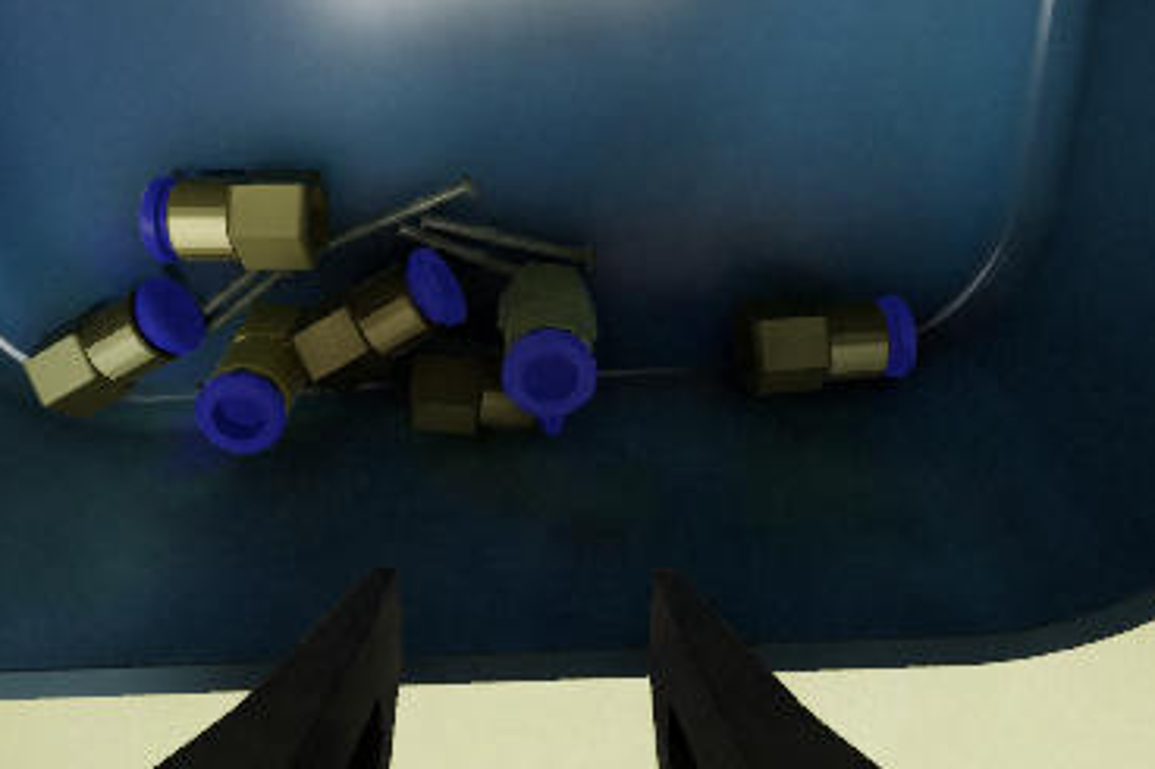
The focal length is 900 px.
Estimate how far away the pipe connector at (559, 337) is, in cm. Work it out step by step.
Physical span ≈ 1.5 cm
Endpoints: (505, 340), (596, 336)
Span in pixels = √((596 − 505)² + (340 − 336)²) = 91 px
Distance = focal length × physical span / span in pixels = 900 × 1.5 / 91 = 14.8 cm
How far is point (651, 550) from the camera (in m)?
0.147
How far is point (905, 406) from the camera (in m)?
0.171
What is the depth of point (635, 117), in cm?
16.1
